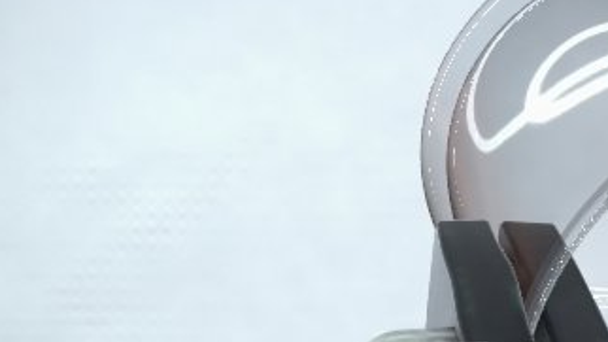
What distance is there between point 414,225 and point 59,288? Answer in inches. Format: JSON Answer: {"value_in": 3.2}
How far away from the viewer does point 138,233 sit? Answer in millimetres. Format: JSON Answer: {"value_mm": 283}
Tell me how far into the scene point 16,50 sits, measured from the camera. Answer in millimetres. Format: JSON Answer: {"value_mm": 266}
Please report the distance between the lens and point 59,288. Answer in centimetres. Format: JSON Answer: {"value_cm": 28.8}
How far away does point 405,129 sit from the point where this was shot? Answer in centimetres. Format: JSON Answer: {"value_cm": 27.6}
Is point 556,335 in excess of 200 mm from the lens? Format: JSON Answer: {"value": false}
